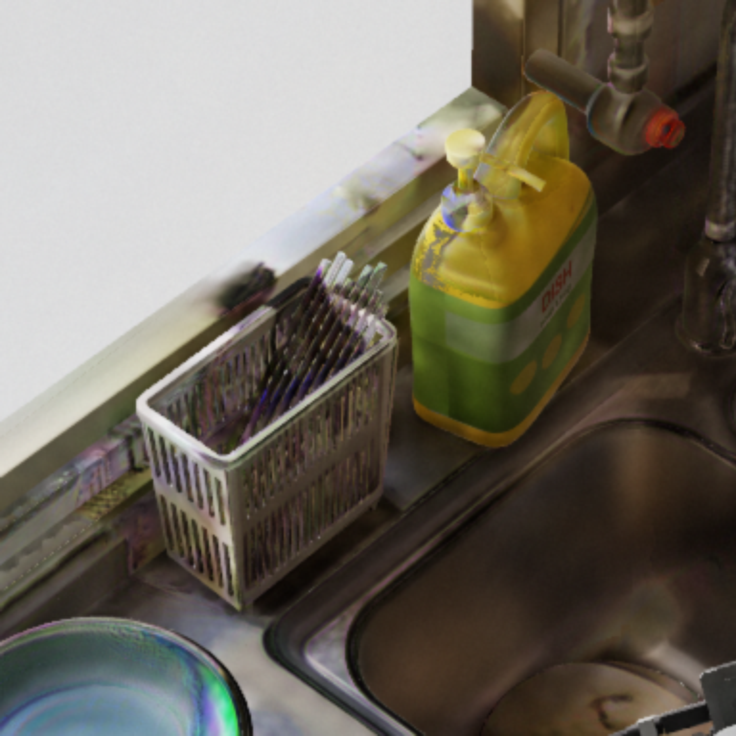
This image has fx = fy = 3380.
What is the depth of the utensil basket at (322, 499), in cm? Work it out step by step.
Real size ≈ 20.9 cm
Opposite edges: (162, 527), (400, 338)
Size in pixels = √((400 − 162)² + (527 − 338)²) = 304 px
Depth = focal length × real size ÷ size in pixels = 3380 × 20.9 ÷ 304 = 232.4 cm
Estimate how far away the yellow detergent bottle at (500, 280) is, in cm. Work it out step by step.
Real size ≈ 24.3 cm
Opposite edges: (489, 446), (512, 107)
Size in pixels = √((512 − 489)² + (446 − 107)²) = 340 px
Depth = focal length × real size ÷ size in pixels = 3380 × 24.3 ÷ 340 = 241.6 cm
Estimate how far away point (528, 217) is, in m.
2.261
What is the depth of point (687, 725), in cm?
174.0
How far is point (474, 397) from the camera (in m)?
2.322
